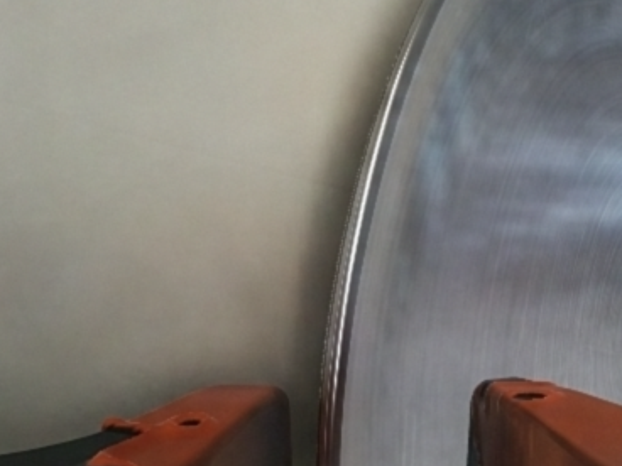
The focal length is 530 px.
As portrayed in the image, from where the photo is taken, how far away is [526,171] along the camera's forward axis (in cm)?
10.1

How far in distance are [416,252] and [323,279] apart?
0.018 meters

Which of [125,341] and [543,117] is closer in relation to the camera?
[125,341]

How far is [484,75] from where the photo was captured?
0.306 ft

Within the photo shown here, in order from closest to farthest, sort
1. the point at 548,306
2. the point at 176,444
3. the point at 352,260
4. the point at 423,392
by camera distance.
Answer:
the point at 176,444 → the point at 352,260 → the point at 423,392 → the point at 548,306

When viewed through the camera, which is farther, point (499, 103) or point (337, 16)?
point (499, 103)

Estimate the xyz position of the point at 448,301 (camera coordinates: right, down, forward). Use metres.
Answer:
(0.024, 0.012, 0.090)

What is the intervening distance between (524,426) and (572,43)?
104 millimetres

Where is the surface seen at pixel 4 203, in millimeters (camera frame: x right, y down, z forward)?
(-35, -3, 53)

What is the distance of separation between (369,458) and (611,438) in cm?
5.1

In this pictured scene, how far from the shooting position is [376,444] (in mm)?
80

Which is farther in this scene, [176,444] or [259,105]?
[259,105]

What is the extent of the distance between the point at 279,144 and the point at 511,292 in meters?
0.057

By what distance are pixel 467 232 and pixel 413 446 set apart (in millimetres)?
40

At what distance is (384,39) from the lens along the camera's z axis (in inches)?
3.19

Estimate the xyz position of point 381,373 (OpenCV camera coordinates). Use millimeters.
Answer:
(11, 22, 80)

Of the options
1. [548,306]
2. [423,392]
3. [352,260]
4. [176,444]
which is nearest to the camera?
[176,444]

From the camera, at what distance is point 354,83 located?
0.078 metres

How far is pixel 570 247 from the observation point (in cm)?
11.2

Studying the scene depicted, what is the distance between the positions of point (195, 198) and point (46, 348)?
26 millimetres

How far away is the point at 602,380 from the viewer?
0.408 ft

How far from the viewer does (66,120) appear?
0.185ft

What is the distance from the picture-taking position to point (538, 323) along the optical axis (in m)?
0.105
